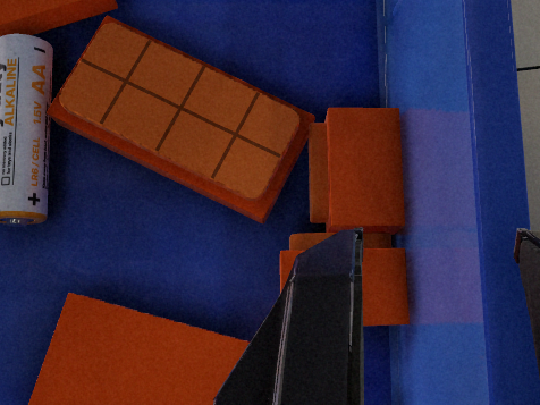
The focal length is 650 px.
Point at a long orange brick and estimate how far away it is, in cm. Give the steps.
Position in the image: (155, 119)
Edge pixels: (74, 65), (291, 171)
Span in pixels = √((291 − 74)² + (171 − 65)²) = 242 px
Real span ≈ 6.3 cm
Depth = focal length × real span / span in pixels = 650 × 6.3 / 242 = 16.9 cm
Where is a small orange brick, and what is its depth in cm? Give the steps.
Position in the image: (340, 178)
Edge pixels: (308, 171), (402, 171)
Span in pixels = 402 − 308 = 94 px
Real span ≈ 2.4 cm
Depth = focal length × real span / span in pixels = 650 × 2.4 / 94 = 16.6 cm
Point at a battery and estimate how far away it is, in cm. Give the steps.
Position in the image: (24, 125)
Edge pixels: (16, 226), (23, 34)
Span in pixels = √((23 − 16)² + (226 − 34)²) = 192 px
Real span ≈ 5.1 cm
Depth = focal length × real span / span in pixels = 650 × 5.1 / 192 = 17.3 cm
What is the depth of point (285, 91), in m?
0.187
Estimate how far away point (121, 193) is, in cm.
17.8
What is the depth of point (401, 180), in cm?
16.8
